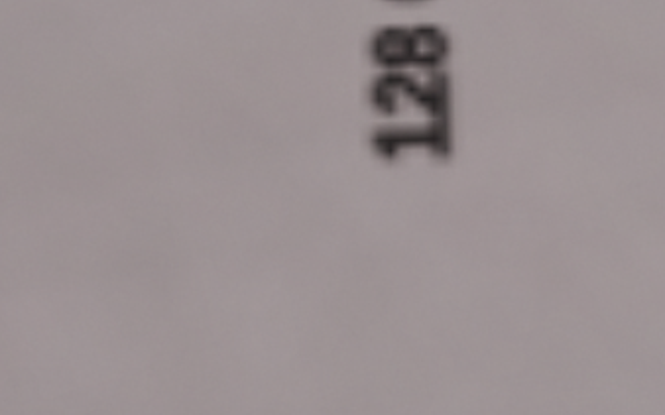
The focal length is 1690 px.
What's the as-the-crow-flies distance from the spot at <323, 199> to the spot at <113, 156> in centimetres? Leave out the unit.

1.7

Say the depth of the spot at <113, 156>. Measure in centimetres. Leave out the unit.

13.1

Distance of the spot at <313, 396> relative to the spot at <443, 264> in centimetres? Leave out the unit.

1.4

